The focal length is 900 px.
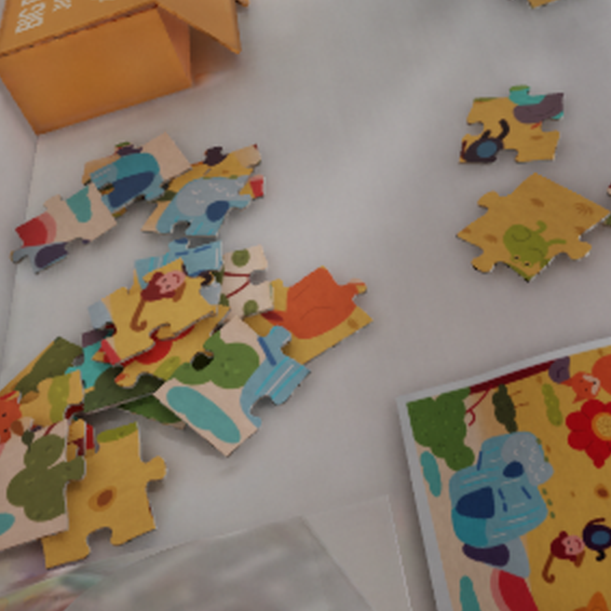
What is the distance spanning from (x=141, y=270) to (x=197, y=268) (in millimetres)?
35

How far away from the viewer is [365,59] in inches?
23.65

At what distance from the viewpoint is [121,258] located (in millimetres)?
533

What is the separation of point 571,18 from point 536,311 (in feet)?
0.796

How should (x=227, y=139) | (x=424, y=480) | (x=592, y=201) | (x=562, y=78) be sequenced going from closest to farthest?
(x=424, y=480), (x=592, y=201), (x=562, y=78), (x=227, y=139)

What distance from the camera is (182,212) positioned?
53.8cm

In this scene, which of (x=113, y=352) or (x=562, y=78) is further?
(x=562, y=78)

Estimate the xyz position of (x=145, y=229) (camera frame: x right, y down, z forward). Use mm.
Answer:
(-95, -45, 537)

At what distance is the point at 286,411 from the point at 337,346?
43 mm

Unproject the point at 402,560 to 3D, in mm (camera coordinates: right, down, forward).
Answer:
(39, 102, 356)

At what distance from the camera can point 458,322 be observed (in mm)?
429

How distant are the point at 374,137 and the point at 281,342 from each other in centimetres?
16.5

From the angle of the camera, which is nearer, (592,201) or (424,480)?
(424,480)

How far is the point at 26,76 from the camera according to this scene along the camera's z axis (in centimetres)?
61.8

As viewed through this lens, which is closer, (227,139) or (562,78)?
(562,78)

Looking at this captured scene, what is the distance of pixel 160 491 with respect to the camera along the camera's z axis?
1.353ft

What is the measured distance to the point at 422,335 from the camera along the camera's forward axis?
43.0 cm

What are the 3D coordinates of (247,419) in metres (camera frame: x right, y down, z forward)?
(-0.027, 0.054, 0.421)

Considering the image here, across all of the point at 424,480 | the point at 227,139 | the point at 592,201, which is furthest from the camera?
the point at 227,139

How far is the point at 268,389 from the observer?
428 mm

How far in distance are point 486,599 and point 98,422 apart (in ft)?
0.706

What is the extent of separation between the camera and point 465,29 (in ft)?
1.942

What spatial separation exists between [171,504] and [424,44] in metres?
0.350
